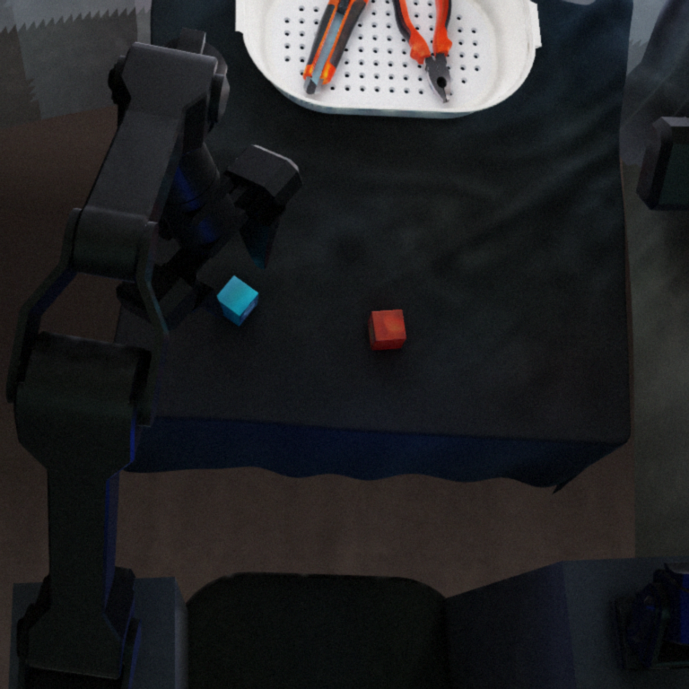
Estimate how far from the lens pixel (42,379) is. Answer in centimetres.

56.9

Depth reading at pixel (560,469), in centimetres?

109.6

Please verify whether the lens is less than 300 cm from the orange pliers at (434,78).

Yes.

